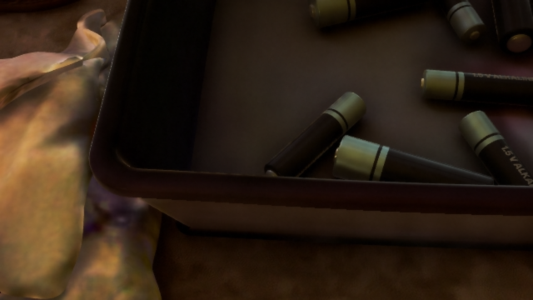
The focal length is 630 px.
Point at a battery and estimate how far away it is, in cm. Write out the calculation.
Location: (487, 134)
Edges: (482, 163), (508, 144)
Span in the image = sqrt((508 - 482)^2 + (163 - 144)^2) = 32 px
Physical span ≈ 1.0 cm
Depth = focal length * physical span / span in the image = 630 * 1.0 / 32 = 19.7 cm
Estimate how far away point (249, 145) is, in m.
0.218
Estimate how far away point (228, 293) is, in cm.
19.4
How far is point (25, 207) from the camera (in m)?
0.158
